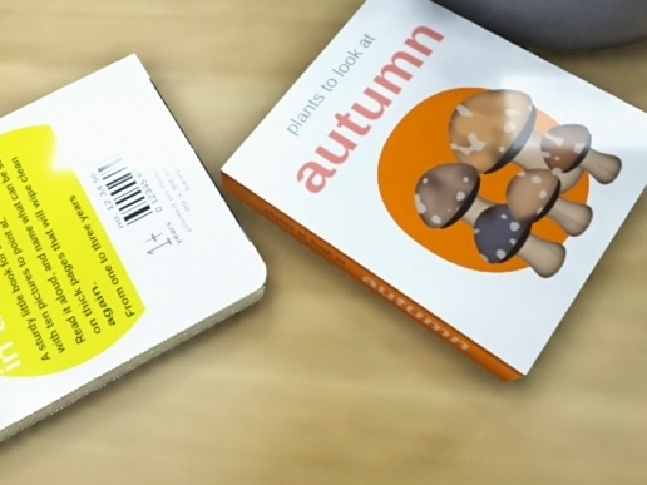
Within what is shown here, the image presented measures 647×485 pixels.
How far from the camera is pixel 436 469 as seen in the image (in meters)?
0.164

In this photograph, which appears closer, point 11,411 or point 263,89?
point 11,411

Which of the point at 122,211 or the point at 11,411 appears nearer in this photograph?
the point at 11,411

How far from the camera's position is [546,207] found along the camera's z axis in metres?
0.182

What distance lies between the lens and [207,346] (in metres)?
0.168

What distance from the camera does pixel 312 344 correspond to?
17.2cm

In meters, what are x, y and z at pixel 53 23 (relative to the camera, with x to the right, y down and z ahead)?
(-0.099, -0.080, 0.203)

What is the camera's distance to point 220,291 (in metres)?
0.161

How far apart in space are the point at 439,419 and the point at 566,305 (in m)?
0.045

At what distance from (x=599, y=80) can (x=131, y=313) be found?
0.170 meters

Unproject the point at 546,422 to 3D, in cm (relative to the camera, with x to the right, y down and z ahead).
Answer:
(5.8, 4.9, 17.3)

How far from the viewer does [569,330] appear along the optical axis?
0.601ft

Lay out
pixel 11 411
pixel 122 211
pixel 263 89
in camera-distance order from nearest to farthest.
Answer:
pixel 11 411
pixel 122 211
pixel 263 89

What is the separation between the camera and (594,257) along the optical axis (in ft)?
0.585

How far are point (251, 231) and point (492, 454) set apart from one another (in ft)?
0.299

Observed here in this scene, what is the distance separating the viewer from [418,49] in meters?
0.198

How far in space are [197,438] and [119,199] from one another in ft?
0.238
